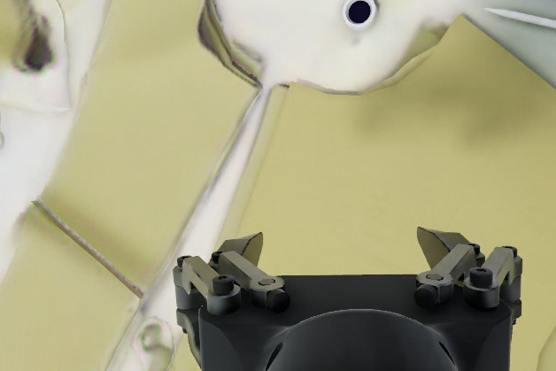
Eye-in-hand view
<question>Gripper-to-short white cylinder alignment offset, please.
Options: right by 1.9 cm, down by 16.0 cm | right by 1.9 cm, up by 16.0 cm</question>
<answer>right by 1.9 cm, up by 16.0 cm</answer>
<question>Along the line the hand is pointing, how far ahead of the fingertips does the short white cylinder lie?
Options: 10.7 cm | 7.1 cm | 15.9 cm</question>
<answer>15.9 cm</answer>
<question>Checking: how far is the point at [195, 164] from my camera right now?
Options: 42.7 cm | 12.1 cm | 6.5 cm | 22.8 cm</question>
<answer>42.7 cm</answer>
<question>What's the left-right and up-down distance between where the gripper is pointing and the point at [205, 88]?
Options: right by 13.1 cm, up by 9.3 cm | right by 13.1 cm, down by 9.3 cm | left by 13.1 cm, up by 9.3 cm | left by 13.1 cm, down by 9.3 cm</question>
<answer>left by 13.1 cm, up by 9.3 cm</answer>
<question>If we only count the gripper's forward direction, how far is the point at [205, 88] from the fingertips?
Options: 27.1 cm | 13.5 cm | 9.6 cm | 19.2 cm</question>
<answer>19.2 cm</answer>
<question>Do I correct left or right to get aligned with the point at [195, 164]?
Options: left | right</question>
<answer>left</answer>
